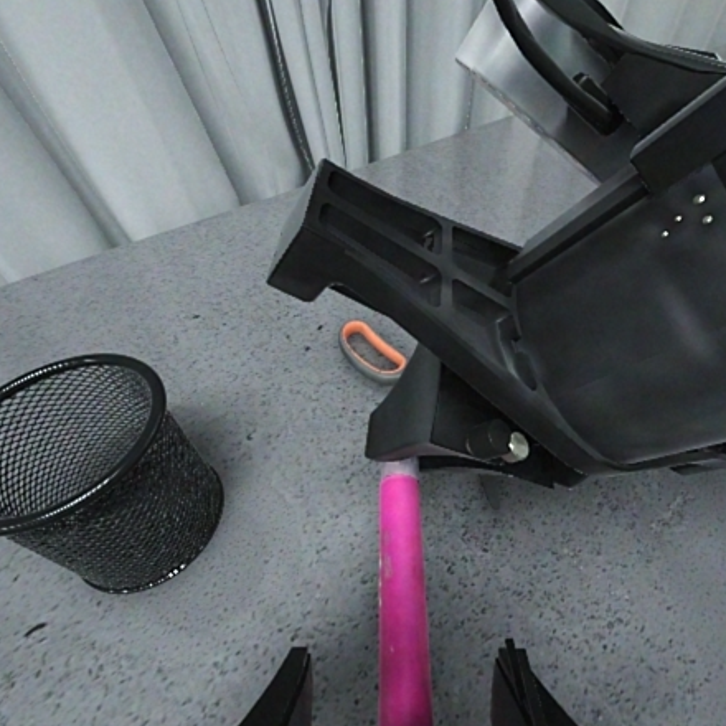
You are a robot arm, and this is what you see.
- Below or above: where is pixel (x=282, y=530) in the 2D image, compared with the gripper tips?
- Above
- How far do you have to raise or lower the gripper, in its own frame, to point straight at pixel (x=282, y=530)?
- 2.3 centimetres down
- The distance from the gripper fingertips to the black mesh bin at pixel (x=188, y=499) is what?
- Around 14.6 centimetres
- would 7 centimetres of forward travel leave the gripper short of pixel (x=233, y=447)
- Yep
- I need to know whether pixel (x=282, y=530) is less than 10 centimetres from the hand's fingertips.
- Nope
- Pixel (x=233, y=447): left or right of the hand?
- Left
